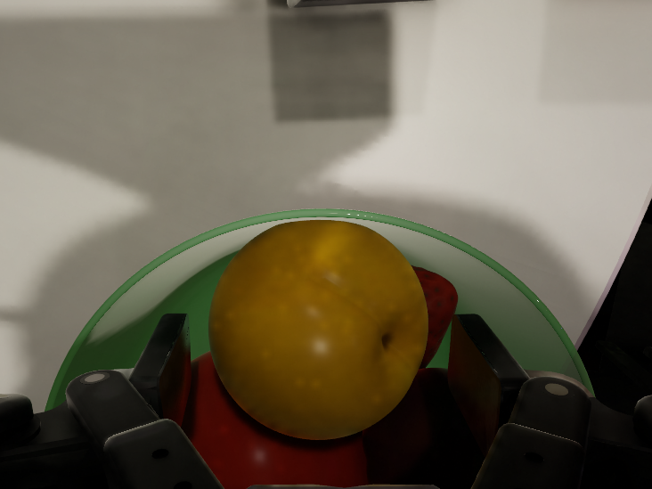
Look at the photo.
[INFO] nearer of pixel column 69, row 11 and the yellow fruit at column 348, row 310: the yellow fruit at column 348, row 310
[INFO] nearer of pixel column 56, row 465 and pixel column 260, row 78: pixel column 56, row 465
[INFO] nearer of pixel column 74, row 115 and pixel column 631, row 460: pixel column 631, row 460
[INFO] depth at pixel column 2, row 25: 20.3 cm
